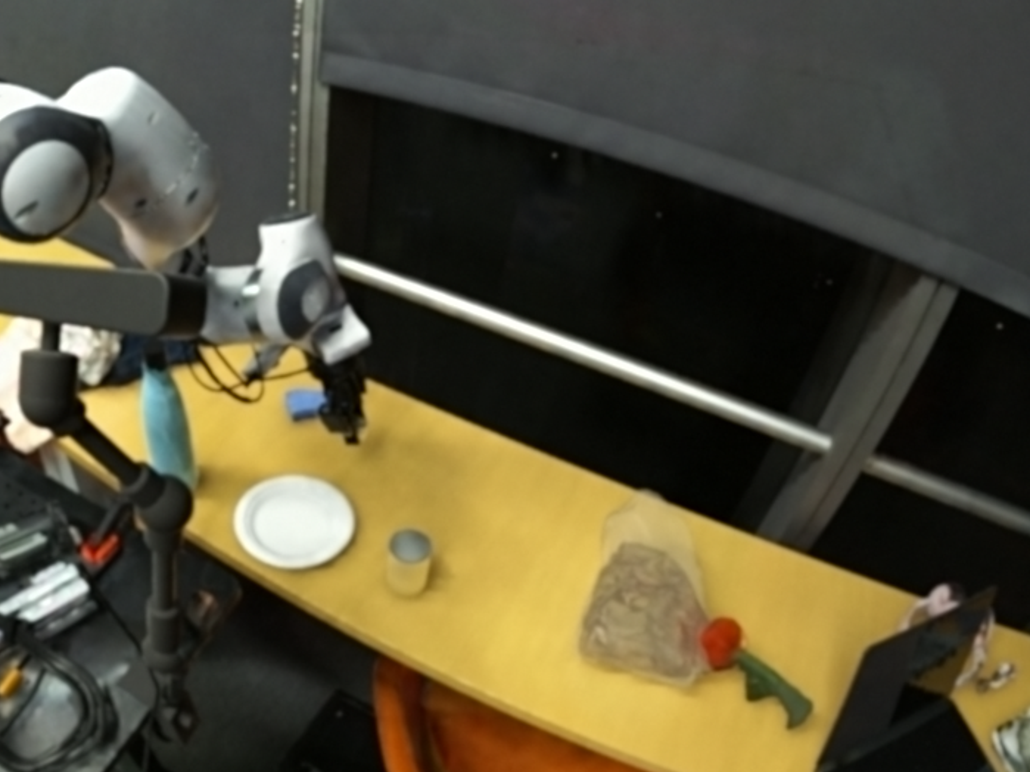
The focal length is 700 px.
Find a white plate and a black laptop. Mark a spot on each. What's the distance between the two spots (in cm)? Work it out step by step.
White plate: at (301, 514), depth ≈ 100.0 cm
Black laptop: at (904, 766), depth ≈ 67.4 cm
Gap in the image plane ≈ 90.2 cm
Depth gap = 100.0 - 67.4 = 32.6 cm
Total distance = sqrt(gap in the image plane^2 + depth gap^2) = sqrt(90.2^2 + 32.6^2) = 95.9 cm
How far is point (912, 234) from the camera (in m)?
0.764
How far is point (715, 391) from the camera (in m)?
1.076
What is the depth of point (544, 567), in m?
0.971
